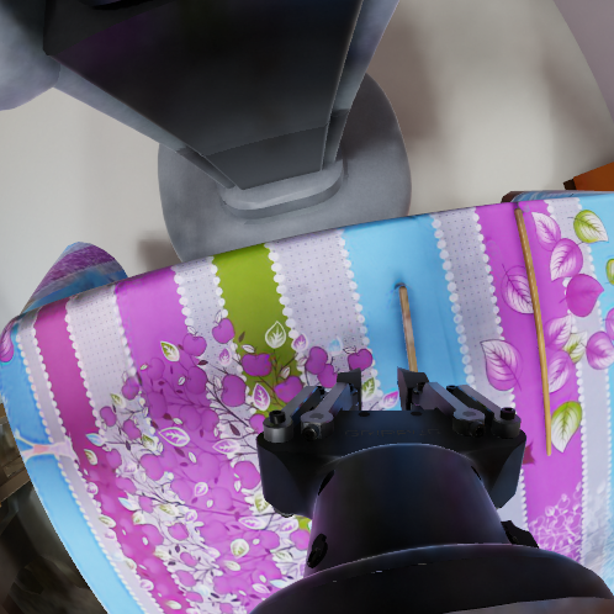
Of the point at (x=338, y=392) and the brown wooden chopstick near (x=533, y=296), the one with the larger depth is the brown wooden chopstick near (x=533, y=296).
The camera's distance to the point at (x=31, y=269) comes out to 101 cm.
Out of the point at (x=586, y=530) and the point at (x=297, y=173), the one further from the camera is the point at (x=297, y=173).
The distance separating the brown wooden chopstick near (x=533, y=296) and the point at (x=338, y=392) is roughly 23 cm.
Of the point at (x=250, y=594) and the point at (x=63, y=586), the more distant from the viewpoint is the point at (x=63, y=586).
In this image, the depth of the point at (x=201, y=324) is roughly 29 cm.
